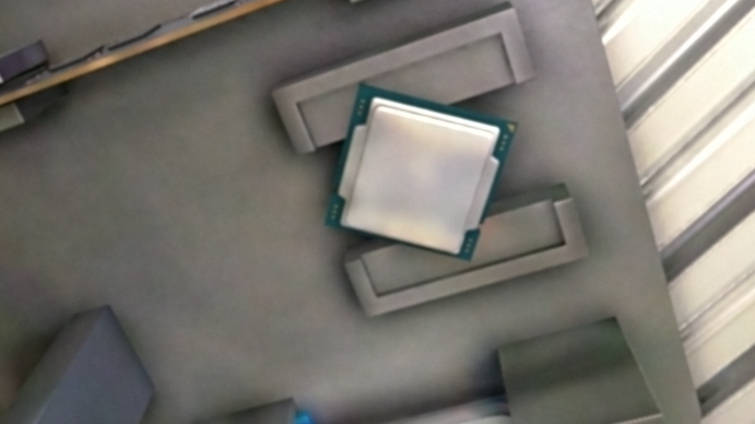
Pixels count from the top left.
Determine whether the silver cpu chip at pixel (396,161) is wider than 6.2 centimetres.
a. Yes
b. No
b. No

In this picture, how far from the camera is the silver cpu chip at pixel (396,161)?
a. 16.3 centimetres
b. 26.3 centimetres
a. 16.3 centimetres

